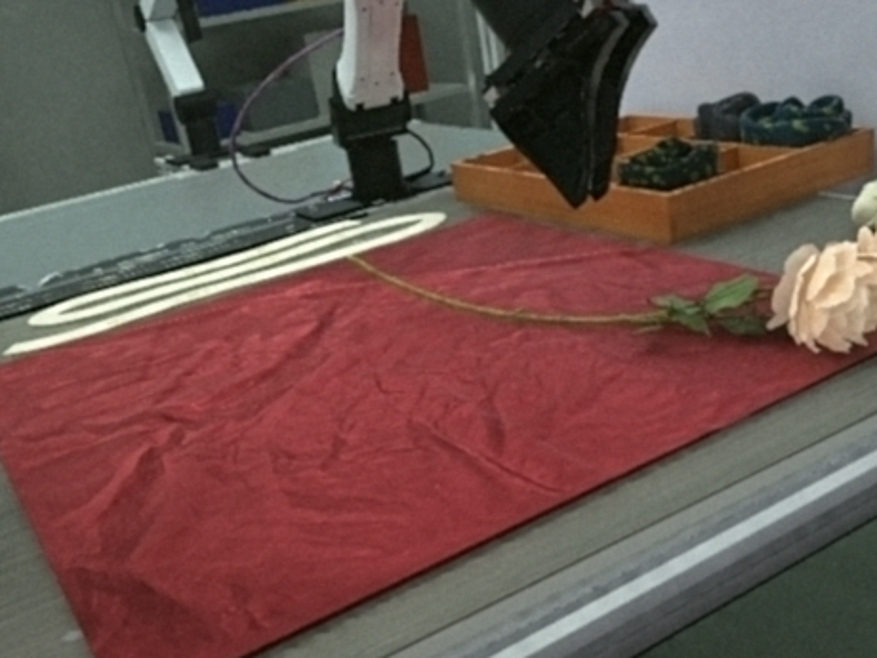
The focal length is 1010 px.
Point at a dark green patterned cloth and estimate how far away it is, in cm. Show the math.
Pixel: (651, 174)
Endpoints: (616, 164), (718, 164)
Span in pixels = 718 - 616 = 102 px
Actual span ≈ 8.7 cm
Distance = focal length * actual span / span in pixels = 1010 * 8.7 / 102 = 86.1 cm
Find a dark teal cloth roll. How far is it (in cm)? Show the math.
Pixel: (803, 124)
Endpoints: (739, 122), (852, 122)
Span in pixels = 852 - 739 = 113 px
Actual span ≈ 10.0 cm
Distance = focal length * actual span / span in pixels = 1010 * 10.0 / 113 = 89.4 cm
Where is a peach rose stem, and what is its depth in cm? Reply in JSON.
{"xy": [830, 313], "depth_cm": 57.6}
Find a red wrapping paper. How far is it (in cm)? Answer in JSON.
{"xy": [193, 554], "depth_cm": 49.7}
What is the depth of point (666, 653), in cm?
152.3
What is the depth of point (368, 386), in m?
0.656
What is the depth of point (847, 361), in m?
0.579
